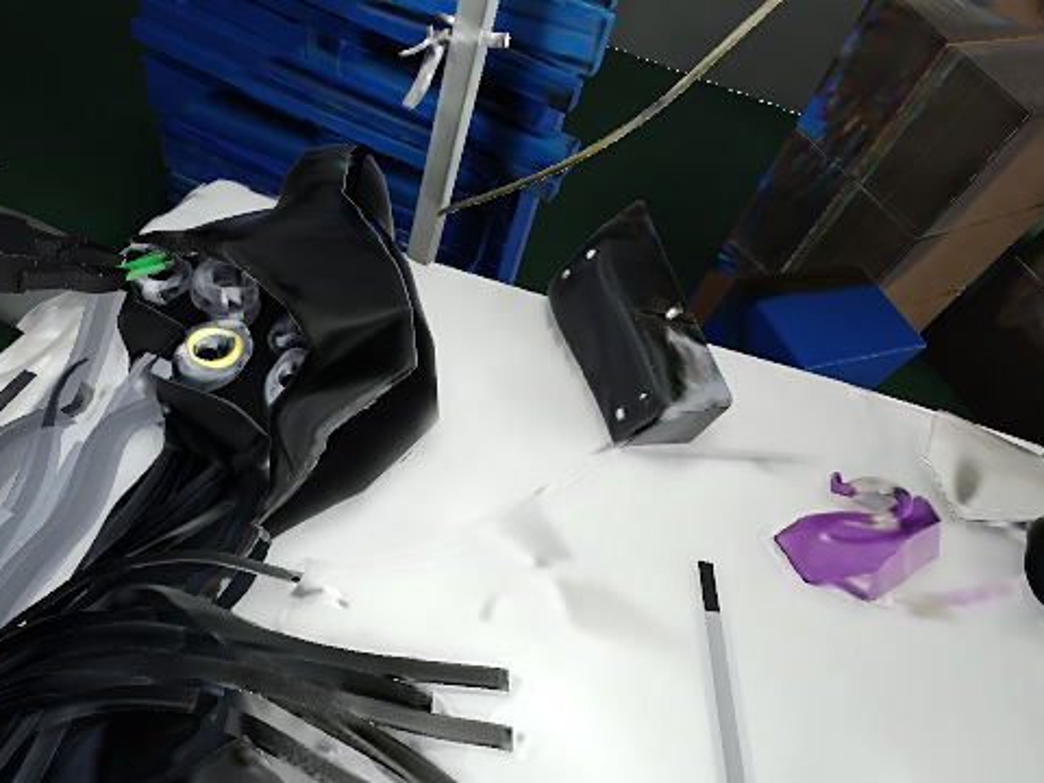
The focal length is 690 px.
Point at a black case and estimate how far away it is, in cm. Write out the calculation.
Position in the image: (607, 286)
Endpoints: (589, 239), (683, 443)
Span in the image = sqrt((683 - 589)^2 + (443 - 239)^2) = 225 px
Actual span: about 30.5 cm
Distance = focal length * actual span / span in the image = 690 * 30.5 / 225 = 93.5 cm
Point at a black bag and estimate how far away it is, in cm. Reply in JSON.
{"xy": [357, 401], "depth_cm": 70.9}
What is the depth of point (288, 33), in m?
1.349
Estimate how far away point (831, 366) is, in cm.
135.1
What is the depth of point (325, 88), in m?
1.337
